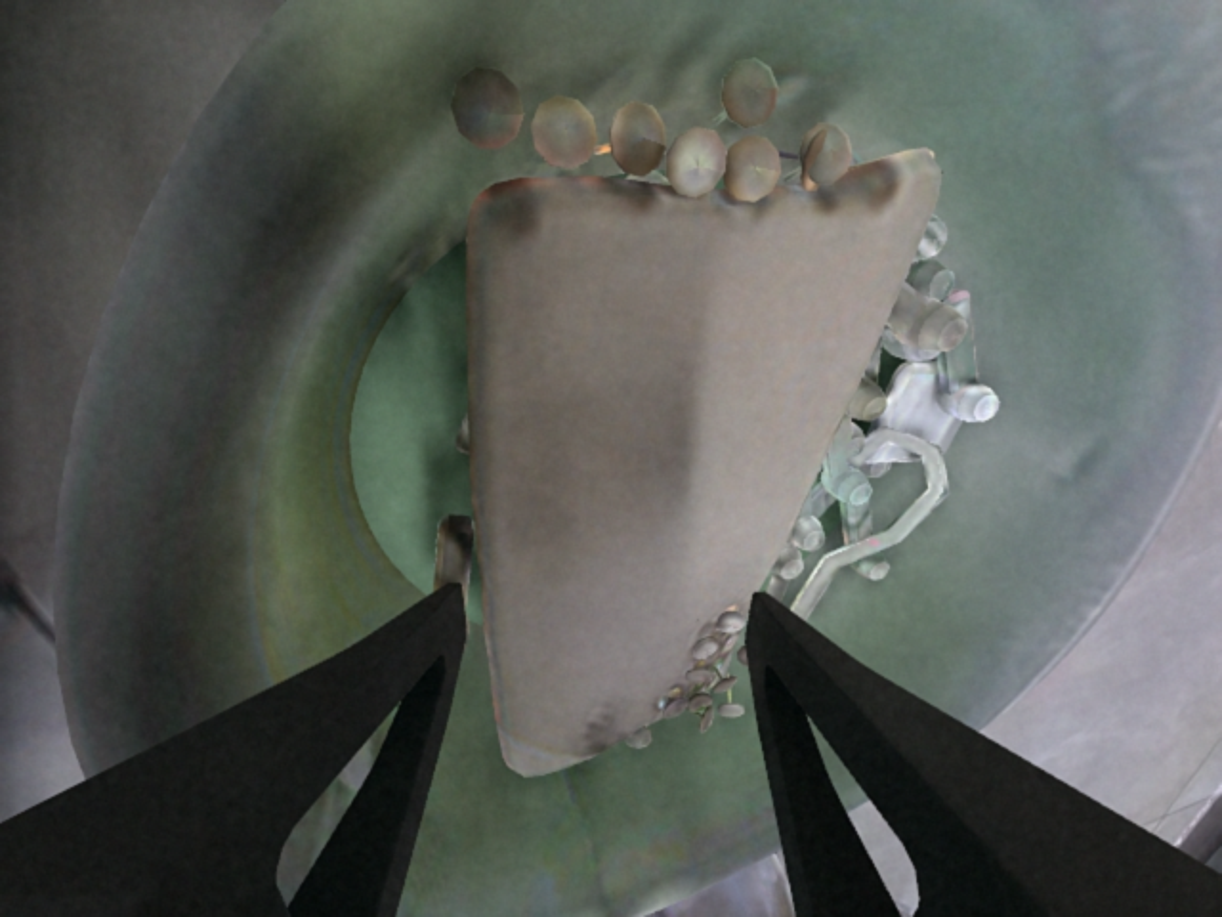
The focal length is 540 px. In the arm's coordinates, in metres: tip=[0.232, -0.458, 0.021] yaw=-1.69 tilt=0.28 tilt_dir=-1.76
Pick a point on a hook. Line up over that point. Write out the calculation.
Hook: at (932, 497)
Going straight down, the gripper lands at: (579, 536)
Gap right in the image ~ 0.150 m
Gap up in the image ~ -0.026 m (measured parallel to the ground, though from here the point appears above the landing spot)
Image right, in the arm's axes = (cos(yaw), sin(yaw)) = (cos(-1.69), sin(-1.69)) = (-0.119, -0.993)
Image up, in the arm's axes = (-sin(yaw), cos(yaw)) = (0.993, -0.119)
Move = gap right * image right + gap up * image up = 0.150 * (-0.119, -0.993) + (-0.026) * (0.993, -0.119) = (-0.044, -0.146) m
Goal = tip + move = (0.232, -0.458) + (-0.044, -0.146) = (0.188, -0.604) m
Length of the move = sqrt((-0.044)**2 + (-0.146)**2) = 0.152 m
Lined up to begin with (within 0.02 m)? 0.152 >= 0.02, so no
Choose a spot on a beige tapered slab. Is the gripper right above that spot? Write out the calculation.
Beige tapered slab: at (598, 297)
Going straight down, the gripper lands at: (579, 536)
Gap right in the image ~ 0.000 m
Gap up in the image ~ 0.064 m
Image right, in the arm's axes = (cos(yaw), sin(yaw)) = (cos(-1.69), sin(-1.69)) = (-0.119, -0.993)
Image up, in the arm's axes = (-sin(yaw), cos(yaw)) = (0.993, -0.119)
Move = gap right * image right + gap up * image up = 0.000 * (-0.119, -0.993) + 0.064 * (0.993, -0.119) = (0.064, -0.008) m
Goal = tip + move = (0.232, -0.458) + (0.064, -0.008) = (0.296, -0.466) m
Length of the move = sqrt(0.064**2 + (-0.008)**2) = 0.064 m
Lined up (within 0.02 m)? 0.064 >= 0.02, so no
